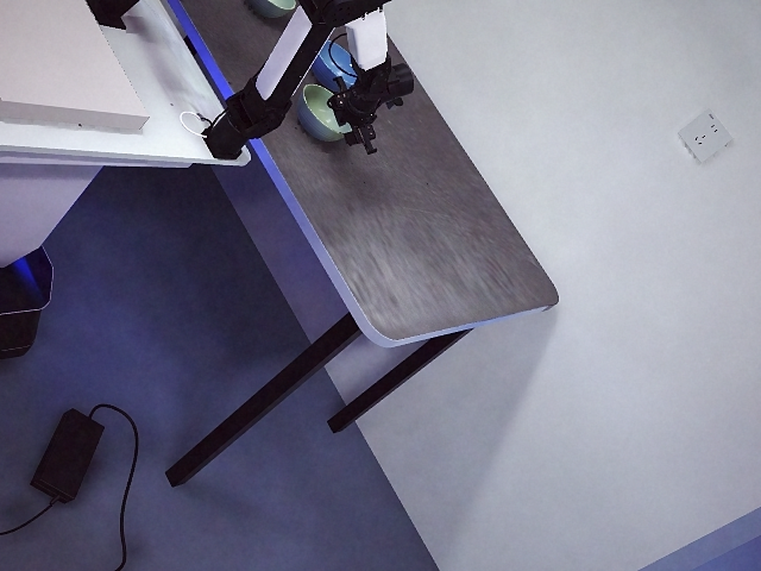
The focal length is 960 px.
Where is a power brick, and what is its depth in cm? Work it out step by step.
Location: (74, 435)
Edge pixels: (46, 448), (87, 468)
Span in the image = sqrt((87 - 46)**2 + (468 - 448)**2) = 46 px
Real span ~ 9.4 cm
Depth = focal length * real span / span in the image = 960 * 9.4 / 46 = 196.2 cm
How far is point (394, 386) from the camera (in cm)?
252.4
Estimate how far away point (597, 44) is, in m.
2.239
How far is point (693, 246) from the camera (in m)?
2.148
